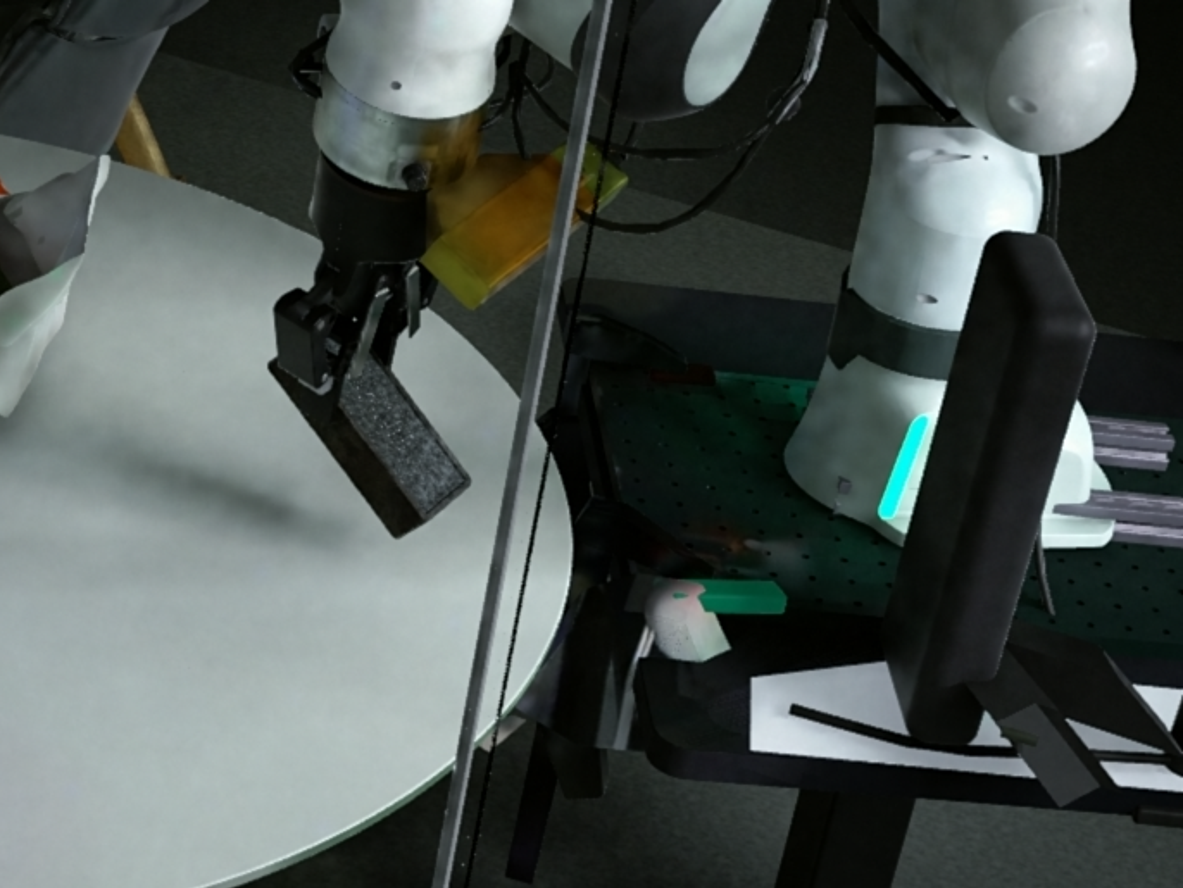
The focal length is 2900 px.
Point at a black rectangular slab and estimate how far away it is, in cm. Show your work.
Location: (970, 499)
Edges: (919, 739), (1053, 239)
Apparent size = √((1053 − 919)² + (739 − 239)²) = 518 px
Actual size ≈ 30.2 cm
Depth = focal length × actual size / apparent size = 2900 × 30.2 / 518 = 169.1 cm
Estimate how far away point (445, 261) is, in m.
1.466
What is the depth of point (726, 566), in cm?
182.9
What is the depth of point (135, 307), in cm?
188.9
